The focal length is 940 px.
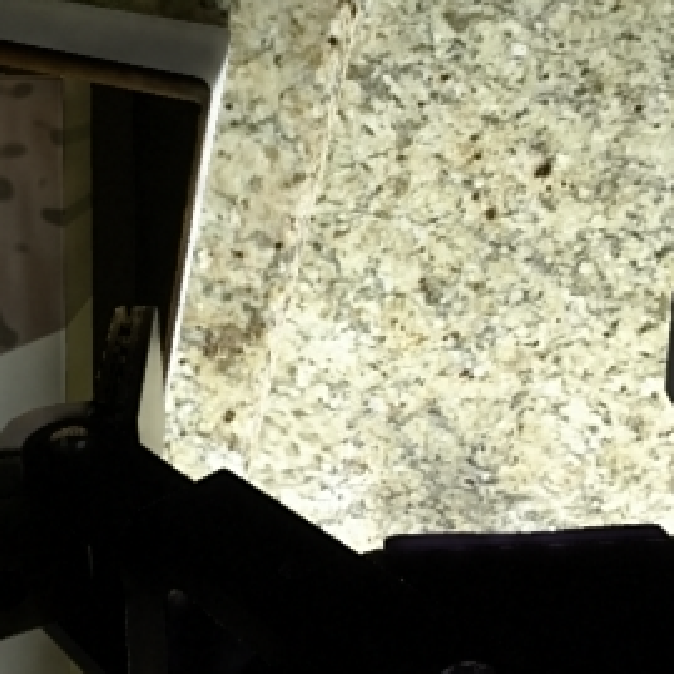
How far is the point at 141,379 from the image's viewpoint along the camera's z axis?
0.425 feet

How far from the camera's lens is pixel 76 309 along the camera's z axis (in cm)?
25.6

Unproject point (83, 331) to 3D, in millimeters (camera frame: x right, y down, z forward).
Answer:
(-74, -2, 268)

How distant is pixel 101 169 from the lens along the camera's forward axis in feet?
1.009

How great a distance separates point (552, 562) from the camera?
0.099 metres

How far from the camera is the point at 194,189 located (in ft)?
0.642

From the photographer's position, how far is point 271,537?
0.298ft

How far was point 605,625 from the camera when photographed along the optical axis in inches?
3.61

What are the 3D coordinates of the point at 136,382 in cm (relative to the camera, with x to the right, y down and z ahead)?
(-2.8, 0.6, 12.9)

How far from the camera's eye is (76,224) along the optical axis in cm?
25.0

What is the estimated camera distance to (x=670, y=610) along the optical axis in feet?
0.307
